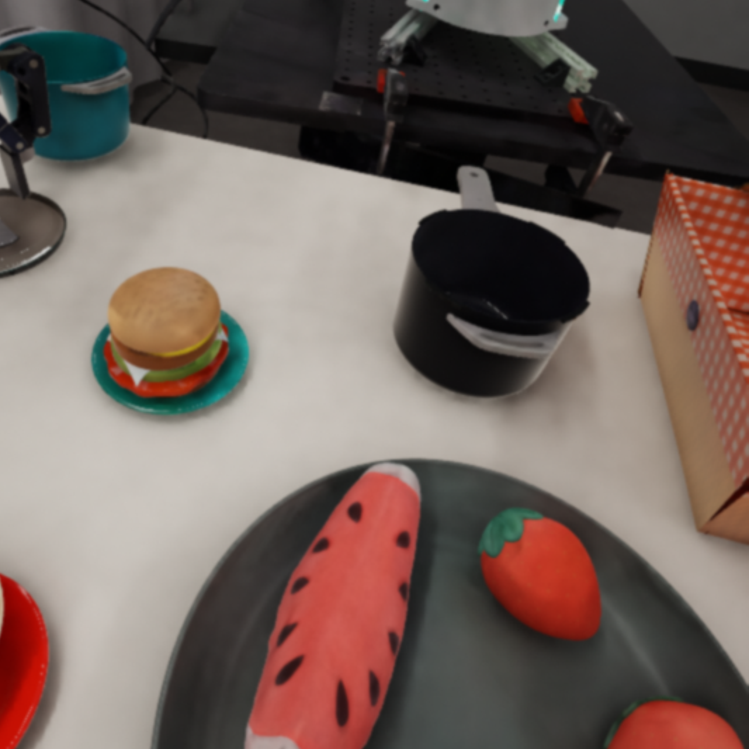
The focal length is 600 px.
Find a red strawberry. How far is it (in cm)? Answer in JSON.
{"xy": [516, 567], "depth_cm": 27.7}
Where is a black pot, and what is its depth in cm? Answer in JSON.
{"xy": [463, 297], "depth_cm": 47.4}
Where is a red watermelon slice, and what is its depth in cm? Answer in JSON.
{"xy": [326, 621], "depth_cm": 24.0}
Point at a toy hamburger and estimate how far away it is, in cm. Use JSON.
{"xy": [179, 344], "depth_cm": 34.2}
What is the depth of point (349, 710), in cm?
22.2
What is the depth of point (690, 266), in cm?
39.0
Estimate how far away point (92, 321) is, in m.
0.42
